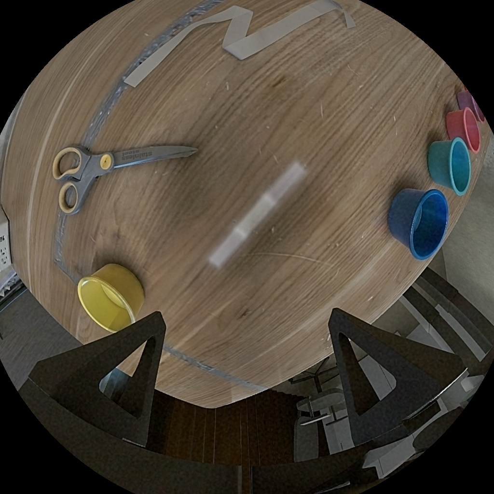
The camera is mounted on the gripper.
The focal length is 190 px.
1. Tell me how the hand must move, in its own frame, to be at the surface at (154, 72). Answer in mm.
left 90 mm, up 193 mm and forward 94 mm
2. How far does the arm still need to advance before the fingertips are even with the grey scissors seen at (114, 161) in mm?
approximately 81 mm
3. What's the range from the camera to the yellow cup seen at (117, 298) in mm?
approximately 204 mm
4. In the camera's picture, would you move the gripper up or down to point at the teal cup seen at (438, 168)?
up
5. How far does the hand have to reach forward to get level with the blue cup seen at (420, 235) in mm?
approximately 82 mm
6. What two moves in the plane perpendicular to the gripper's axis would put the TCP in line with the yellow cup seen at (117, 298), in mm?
left 175 mm and down 67 mm
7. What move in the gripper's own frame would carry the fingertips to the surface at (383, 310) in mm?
right 220 mm, down 107 mm and forward 99 mm
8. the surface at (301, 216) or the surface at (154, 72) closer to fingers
the surface at (301, 216)
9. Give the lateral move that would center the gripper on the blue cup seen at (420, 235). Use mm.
right 222 mm
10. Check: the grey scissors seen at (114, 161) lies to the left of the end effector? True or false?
true
